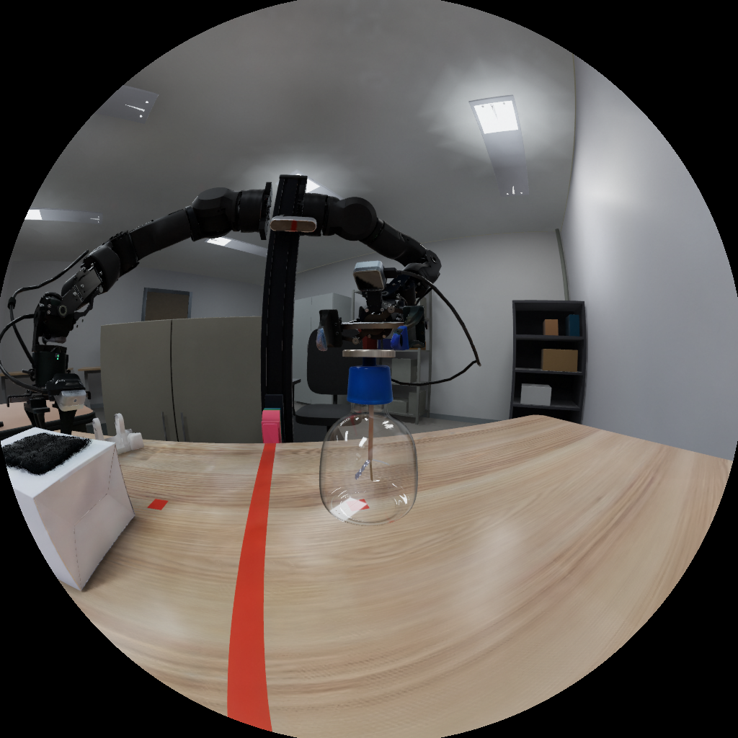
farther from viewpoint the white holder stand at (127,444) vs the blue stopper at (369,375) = the white holder stand
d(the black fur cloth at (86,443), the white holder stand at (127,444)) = 22.2 centimetres
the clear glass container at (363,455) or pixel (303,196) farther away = pixel (303,196)
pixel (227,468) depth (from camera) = 29.7 centimetres
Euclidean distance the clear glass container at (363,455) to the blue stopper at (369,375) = 6.6 centimetres
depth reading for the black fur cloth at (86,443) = 11.7 centimetres
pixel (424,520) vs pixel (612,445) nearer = pixel (424,520)
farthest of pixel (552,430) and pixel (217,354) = pixel (217,354)
